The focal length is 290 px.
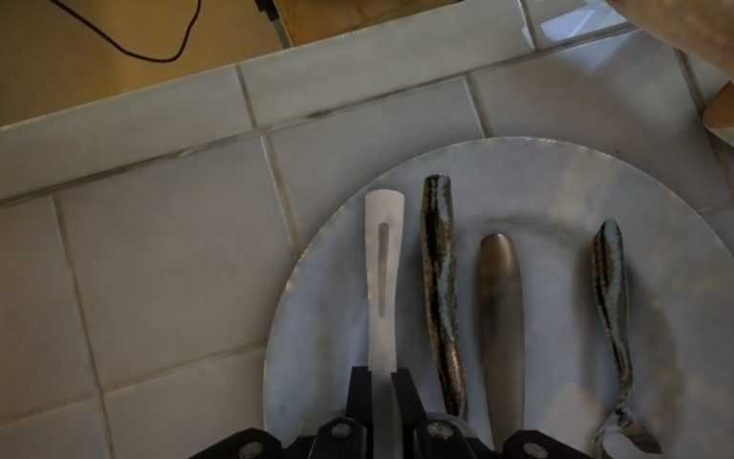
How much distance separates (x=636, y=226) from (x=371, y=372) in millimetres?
131

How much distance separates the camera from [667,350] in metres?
0.131

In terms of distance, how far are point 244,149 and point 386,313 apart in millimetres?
110

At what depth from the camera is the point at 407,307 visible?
13.6 cm

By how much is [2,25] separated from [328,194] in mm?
1858

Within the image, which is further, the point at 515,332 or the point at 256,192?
the point at 256,192

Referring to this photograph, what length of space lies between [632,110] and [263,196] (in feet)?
0.647

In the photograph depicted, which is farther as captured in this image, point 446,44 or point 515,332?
point 446,44

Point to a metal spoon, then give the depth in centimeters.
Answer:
(608, 249), 13.0 centimeters

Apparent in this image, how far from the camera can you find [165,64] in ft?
3.659

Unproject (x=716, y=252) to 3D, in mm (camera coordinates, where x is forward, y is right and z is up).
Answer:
(125, 148, -10)

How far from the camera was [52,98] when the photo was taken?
1.105 metres

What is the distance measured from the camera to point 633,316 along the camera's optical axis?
13.5cm

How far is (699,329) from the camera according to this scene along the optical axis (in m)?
0.127

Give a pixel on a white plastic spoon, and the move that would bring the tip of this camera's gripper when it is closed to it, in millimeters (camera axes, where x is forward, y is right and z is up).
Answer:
[382,344], offset (-3, 0, 20)

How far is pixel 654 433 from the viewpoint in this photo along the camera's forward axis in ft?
0.426

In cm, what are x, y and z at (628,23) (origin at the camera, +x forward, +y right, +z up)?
(15.8, 14.1, 11.1)

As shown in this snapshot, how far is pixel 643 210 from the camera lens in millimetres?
128

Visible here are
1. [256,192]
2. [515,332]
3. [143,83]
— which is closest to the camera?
[515,332]
